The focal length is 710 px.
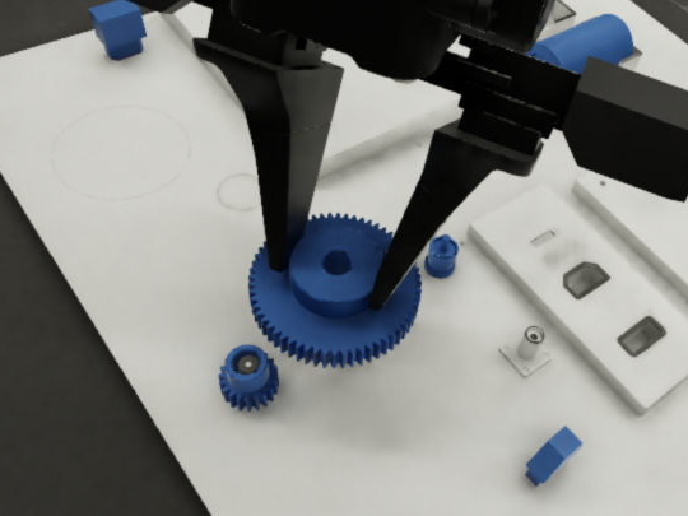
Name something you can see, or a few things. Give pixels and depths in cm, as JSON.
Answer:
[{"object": "blue gear", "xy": [266, 380], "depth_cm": 27.8}, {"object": "small blue block", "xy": [537, 469], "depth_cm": 25.6}]

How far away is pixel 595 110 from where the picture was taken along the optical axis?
0.180m

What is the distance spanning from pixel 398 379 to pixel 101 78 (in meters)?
0.225

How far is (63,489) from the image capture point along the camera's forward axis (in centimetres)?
27.0

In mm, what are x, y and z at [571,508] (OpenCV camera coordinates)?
(87, 97, 260)

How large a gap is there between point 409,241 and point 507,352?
3.86 inches

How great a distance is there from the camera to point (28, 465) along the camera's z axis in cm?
27.6

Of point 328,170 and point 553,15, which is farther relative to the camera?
point 553,15

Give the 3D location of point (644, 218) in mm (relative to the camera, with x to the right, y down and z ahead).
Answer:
(149, -20, 336)

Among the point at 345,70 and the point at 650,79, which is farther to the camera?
the point at 345,70

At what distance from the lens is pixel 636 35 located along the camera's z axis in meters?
0.439

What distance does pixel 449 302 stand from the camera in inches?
12.39

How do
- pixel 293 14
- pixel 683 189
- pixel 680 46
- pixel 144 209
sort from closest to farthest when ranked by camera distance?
pixel 293 14, pixel 683 189, pixel 144 209, pixel 680 46

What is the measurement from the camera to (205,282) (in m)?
0.317

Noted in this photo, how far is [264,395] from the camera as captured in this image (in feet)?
0.903

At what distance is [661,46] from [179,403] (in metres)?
0.359

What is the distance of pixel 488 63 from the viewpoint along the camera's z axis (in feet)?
0.691

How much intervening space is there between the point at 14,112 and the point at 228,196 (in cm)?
11.4
